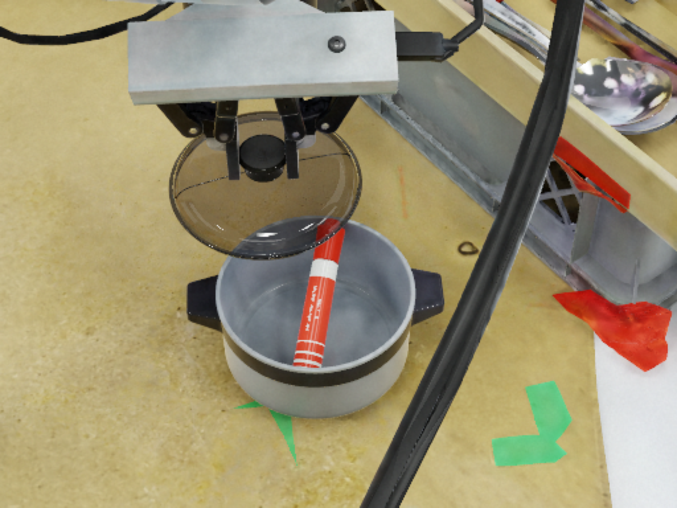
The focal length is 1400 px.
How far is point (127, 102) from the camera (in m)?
1.069
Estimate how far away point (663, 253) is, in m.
0.911
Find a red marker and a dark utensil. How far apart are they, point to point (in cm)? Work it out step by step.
Red marker: at (321, 274), depth ≈ 89.0 cm
Dark utensil: at (652, 42), depth ≈ 92.3 cm
Offset across the image ≈ 26.5 cm
Depth offset = 92.3 − 89.0 = 3.3 cm
Total distance = √(offset across the image² + depth offset²) = √(26.5² + 3.3²) = 26.7 cm
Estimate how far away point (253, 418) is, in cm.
88.4
